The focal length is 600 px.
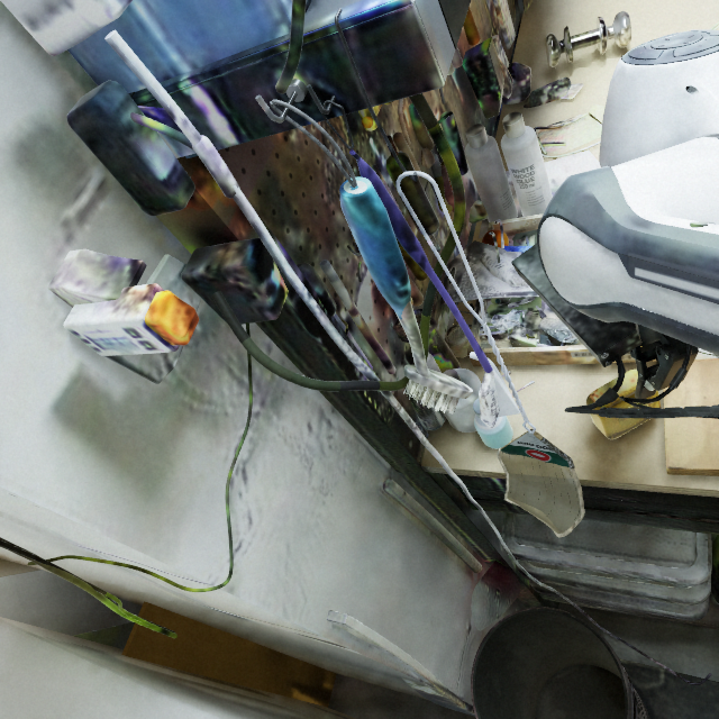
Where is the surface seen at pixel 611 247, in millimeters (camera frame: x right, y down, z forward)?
(144, -64, 340)

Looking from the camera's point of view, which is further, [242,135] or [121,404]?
[121,404]

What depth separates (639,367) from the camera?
59.4 cm

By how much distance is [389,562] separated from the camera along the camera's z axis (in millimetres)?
849

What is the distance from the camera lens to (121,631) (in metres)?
1.251

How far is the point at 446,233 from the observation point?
3.120ft

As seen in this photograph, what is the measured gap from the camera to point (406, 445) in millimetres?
763

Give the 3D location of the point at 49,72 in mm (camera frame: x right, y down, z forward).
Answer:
(-219, -203, 421)

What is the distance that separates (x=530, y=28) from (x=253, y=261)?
112.7cm

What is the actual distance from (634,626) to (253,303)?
1332 millimetres

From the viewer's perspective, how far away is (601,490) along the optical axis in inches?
30.50

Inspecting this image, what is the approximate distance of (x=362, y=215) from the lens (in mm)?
374

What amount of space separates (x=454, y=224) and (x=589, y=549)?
2.535 ft

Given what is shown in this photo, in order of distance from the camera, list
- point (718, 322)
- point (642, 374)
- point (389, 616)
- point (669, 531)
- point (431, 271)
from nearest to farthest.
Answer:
point (718, 322) → point (431, 271) → point (642, 374) → point (389, 616) → point (669, 531)

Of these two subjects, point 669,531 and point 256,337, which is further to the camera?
point 669,531

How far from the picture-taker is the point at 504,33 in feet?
3.912

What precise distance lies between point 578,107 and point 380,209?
34.63 inches
